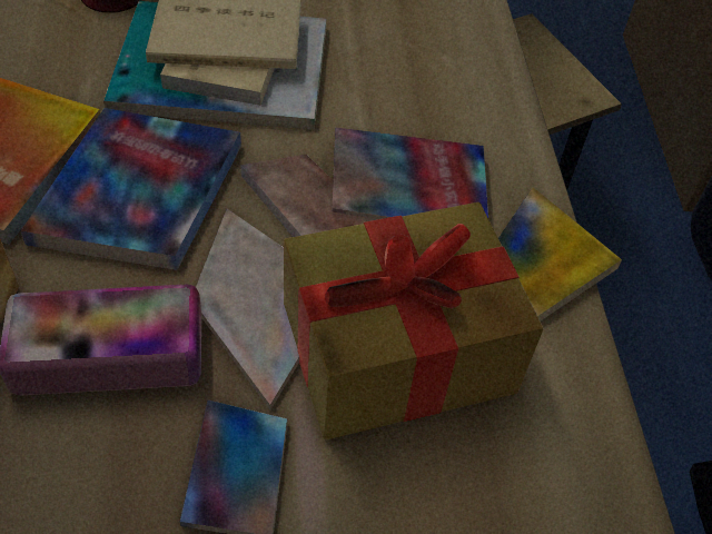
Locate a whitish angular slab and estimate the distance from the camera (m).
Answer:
(264, 357), 0.903 m

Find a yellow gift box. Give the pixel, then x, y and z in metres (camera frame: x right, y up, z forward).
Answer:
(395, 344), at (0.035, -0.068, 0.796)

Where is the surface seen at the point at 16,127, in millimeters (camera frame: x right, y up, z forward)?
(-400, 164, 1060)

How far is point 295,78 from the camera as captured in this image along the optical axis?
1.152 metres

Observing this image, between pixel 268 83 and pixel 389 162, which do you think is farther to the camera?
pixel 268 83

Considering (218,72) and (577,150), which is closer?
(218,72)

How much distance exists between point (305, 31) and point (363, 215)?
33.5 centimetres

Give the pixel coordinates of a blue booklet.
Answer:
(241, 488)

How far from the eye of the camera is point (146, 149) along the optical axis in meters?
1.051

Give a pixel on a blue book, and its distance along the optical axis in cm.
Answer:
(119, 167), 103.1 cm

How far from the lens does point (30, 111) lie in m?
1.077

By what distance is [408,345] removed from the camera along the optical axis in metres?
0.796

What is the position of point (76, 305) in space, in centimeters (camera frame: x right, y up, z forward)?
(-27.3, -3.7, 87.9)

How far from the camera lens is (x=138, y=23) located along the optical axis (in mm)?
1200

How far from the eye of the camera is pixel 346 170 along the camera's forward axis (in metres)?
1.049

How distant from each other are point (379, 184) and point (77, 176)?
344 millimetres

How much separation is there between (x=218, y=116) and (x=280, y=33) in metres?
0.137

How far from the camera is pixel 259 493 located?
81.5cm

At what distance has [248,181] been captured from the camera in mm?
1054

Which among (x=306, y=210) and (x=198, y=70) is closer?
(x=306, y=210)

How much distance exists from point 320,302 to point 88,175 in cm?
36.5

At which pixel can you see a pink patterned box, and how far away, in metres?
(122, 353), 0.845 metres
